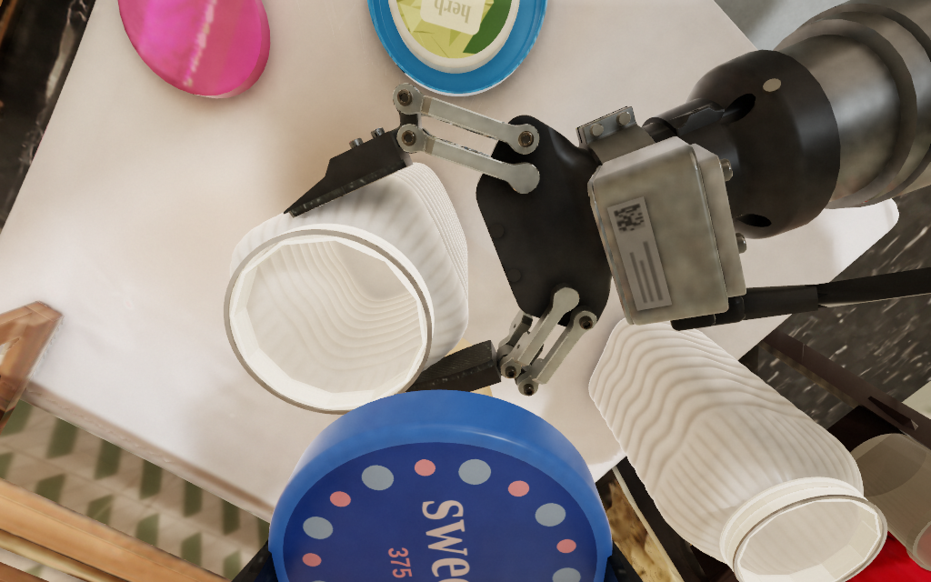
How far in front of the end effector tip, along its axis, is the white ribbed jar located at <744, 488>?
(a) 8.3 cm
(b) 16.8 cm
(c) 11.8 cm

(a) 8.3 cm

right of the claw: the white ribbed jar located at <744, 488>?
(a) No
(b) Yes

(b) Yes

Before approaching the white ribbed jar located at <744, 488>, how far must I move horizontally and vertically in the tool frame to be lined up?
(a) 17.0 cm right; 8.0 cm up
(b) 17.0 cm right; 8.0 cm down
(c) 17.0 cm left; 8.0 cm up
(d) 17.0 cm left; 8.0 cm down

(b) 17.0 cm right; 8.0 cm down

